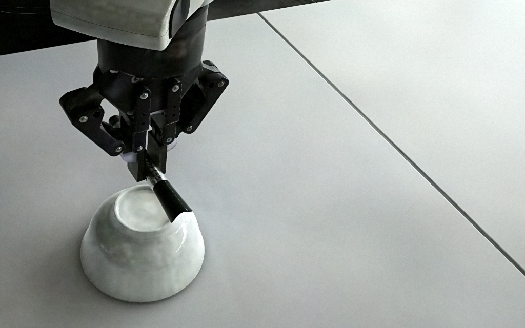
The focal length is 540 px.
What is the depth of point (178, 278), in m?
0.524
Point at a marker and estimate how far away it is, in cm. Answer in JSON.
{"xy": [156, 174], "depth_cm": 45.9}
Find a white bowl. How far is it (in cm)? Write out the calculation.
Position in the image: (147, 270)
Endpoints: (92, 218), (193, 279)
Size in pixels = √((193 − 92)² + (279 − 218)²) = 118 px
Actual size ≈ 11.5 cm
Distance = focal length × actual size ÷ size in pixels = 540 × 11.5 ÷ 118 = 52.6 cm
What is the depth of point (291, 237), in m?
0.607
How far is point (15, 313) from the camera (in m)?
0.489
